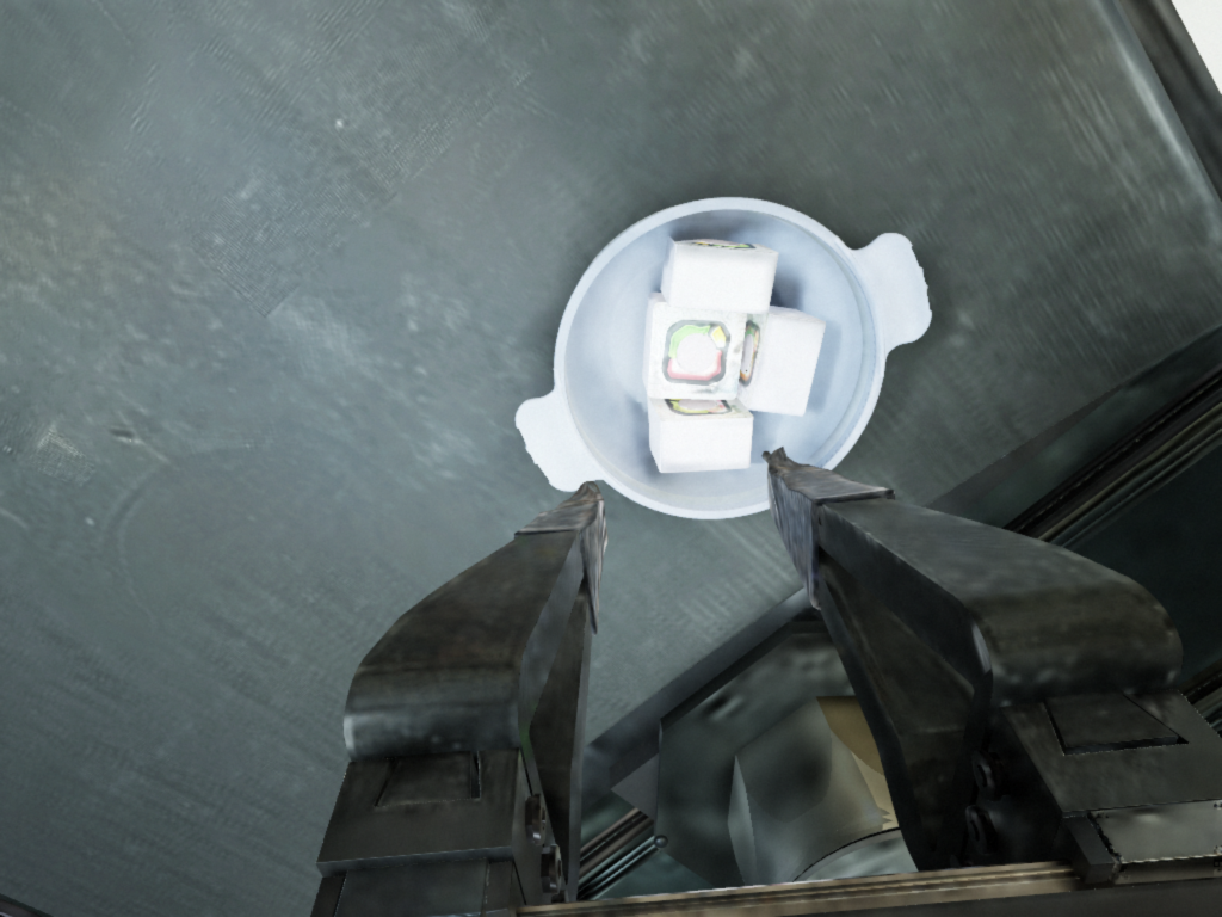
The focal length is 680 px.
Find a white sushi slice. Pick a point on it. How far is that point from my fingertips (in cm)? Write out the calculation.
Where the fingertips would meet: at (682, 482), depth ≈ 15.2 cm
White sushi slice: at (710, 270), depth ≈ 24.0 cm
Ahead = object depth - fingertip depth = 24.0 - 15.2 = 8.8 cm
Right of the fingertips ≈ 1.9 cm
Down from the fingertips ≈ -7.2 cm
Total distance = √(ahead² + right² + down²) = √(8.8² + 1.9² + (-7.2)²) = 11.5 cm
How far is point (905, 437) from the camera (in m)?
0.317
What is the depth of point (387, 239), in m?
0.271
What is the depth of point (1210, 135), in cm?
27.2
